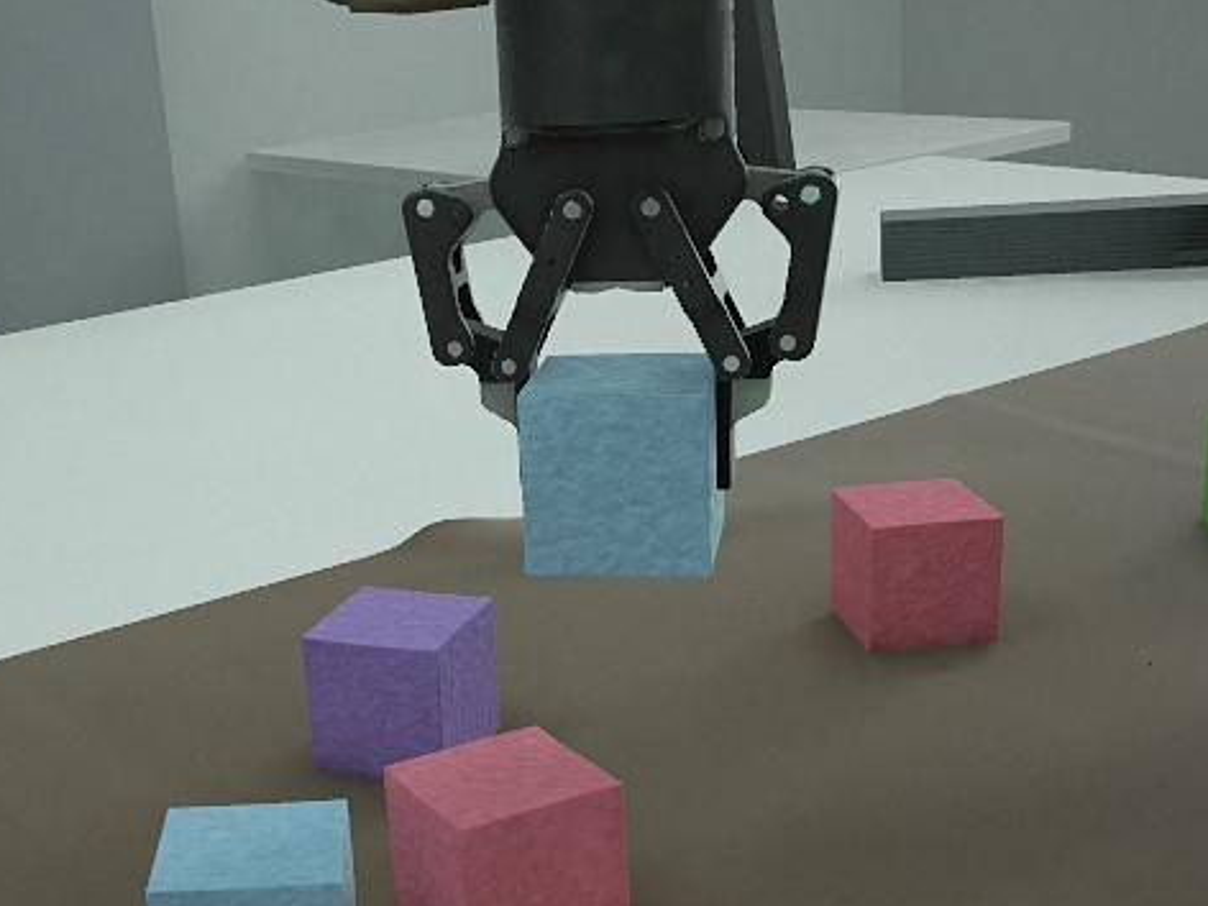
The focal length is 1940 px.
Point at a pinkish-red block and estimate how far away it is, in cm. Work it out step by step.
Location: (935, 548)
Endpoints: (832, 565), (1000, 565)
Size in pixels = 1000 - 832 = 168 px
Actual size ≈ 8.2 cm
Distance from the camera = focal length * actual size / size in pixels = 1940 * 8.2 / 168 = 94.7 cm
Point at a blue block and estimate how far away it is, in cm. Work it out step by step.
Location: (620, 505)
Endpoints: (520, 464), (715, 464)
Size in pixels = 715 - 520 = 195 px
Actual size ≈ 6.3 cm
Distance from the camera = focal length * actual size / size in pixels = 1940 * 6.3 / 195 = 62.7 cm
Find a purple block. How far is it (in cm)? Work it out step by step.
Location: (367, 717)
Endpoints: (307, 686), (495, 676)
Size in pixels = sqrt((495 - 307)^2 + (686 - 676)^2) = 188 px
Actual size ≈ 8.4 cm
Distance from the camera = focal length * actual size / size in pixels = 1940 * 8.4 / 188 = 86.7 cm
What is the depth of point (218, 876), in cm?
61.2
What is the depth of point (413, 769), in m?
0.68
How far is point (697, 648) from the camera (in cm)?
92.4
